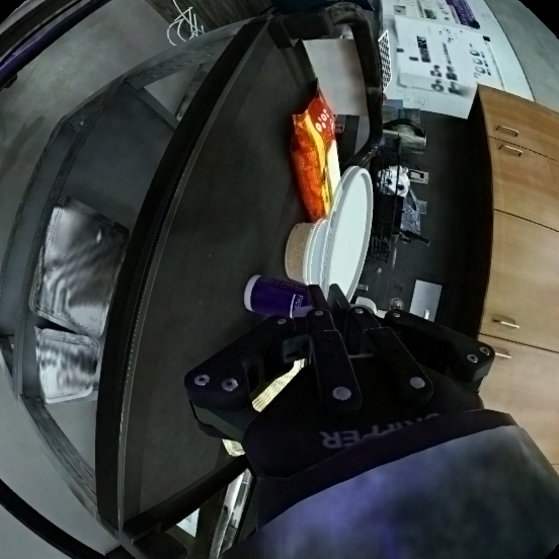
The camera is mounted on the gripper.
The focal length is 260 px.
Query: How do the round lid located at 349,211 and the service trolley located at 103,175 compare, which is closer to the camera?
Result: The round lid, it seems.
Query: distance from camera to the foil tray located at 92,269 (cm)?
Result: 35.5 centimeters from the camera.
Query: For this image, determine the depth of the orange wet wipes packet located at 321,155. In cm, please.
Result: I'd estimate 34.0 centimeters.
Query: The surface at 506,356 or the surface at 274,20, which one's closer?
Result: Going with the surface at 274,20.
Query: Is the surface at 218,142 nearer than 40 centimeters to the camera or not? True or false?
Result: true
